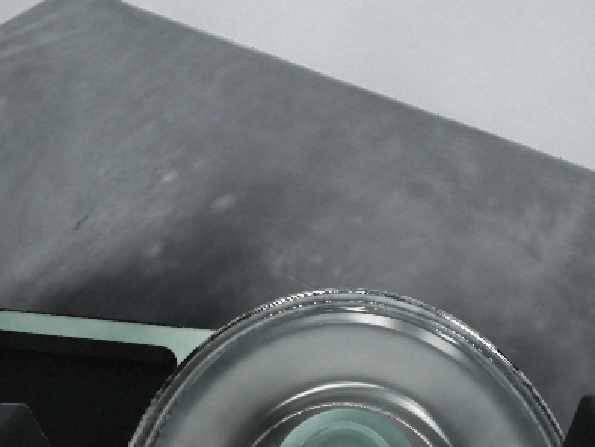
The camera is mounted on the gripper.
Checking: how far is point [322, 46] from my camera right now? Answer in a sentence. The picture puts point [322, 46] at a depth of 0.516 m.
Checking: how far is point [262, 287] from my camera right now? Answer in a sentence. The picture puts point [262, 287] at a depth of 0.382 m.
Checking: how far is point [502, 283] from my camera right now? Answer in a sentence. The picture puts point [502, 283] at a depth of 0.365 m.
